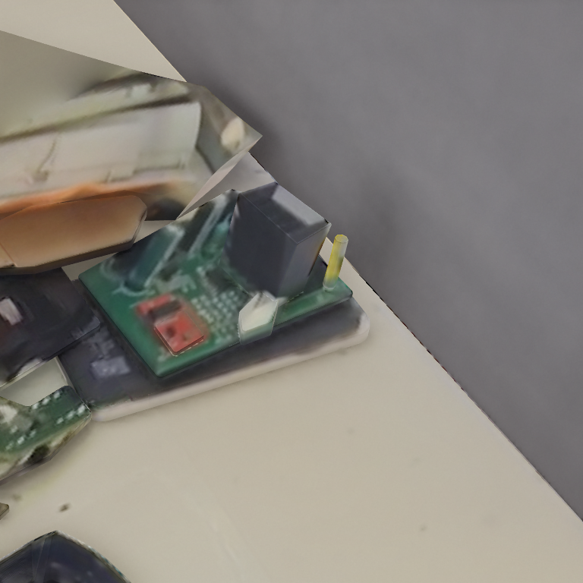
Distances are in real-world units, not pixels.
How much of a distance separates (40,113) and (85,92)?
1.9 centimetres

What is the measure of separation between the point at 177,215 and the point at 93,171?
1.20 inches

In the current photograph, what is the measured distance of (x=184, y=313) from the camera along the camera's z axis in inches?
12.78

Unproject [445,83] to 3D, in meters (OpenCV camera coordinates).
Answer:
(0.041, -0.055, 0.298)

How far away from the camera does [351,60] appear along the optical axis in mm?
332

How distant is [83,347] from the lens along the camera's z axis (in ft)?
1.054

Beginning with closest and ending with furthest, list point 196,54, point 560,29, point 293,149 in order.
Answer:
point 560,29, point 293,149, point 196,54

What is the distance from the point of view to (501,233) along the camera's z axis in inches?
11.70

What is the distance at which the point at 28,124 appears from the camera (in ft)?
1.232

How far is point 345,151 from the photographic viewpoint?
1.151ft

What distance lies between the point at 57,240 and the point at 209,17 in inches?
4.46

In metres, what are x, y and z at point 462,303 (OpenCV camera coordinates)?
(0.049, 0.003, 0.322)

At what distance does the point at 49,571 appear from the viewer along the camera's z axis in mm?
261

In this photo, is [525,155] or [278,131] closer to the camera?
[525,155]

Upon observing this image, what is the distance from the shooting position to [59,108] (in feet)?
1.258

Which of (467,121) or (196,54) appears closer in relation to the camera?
(467,121)
